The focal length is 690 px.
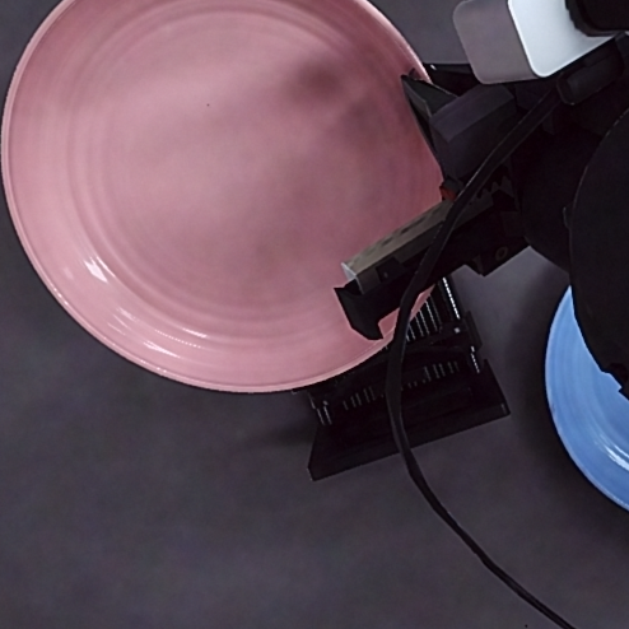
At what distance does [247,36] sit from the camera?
0.291m

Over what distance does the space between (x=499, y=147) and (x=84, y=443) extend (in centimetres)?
42.1

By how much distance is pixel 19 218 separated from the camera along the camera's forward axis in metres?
0.320

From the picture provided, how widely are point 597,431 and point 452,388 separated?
10.3 cm

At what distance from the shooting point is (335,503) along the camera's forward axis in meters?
0.487

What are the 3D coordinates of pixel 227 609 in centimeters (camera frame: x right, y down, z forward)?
(-5.8, 20.0, 50.9)

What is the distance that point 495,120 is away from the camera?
202 millimetres

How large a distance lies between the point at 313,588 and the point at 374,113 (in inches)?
13.38

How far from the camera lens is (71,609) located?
0.526 metres

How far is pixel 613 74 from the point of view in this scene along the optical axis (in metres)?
0.152

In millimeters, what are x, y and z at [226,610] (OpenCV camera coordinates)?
(-59, 201, 509)

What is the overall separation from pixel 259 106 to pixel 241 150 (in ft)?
0.073

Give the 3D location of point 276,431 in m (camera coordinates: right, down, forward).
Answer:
(-0.024, 0.077, 0.487)

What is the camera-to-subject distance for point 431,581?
0.484 meters

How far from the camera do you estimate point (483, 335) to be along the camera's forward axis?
457 mm

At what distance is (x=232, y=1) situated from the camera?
28.3 centimetres
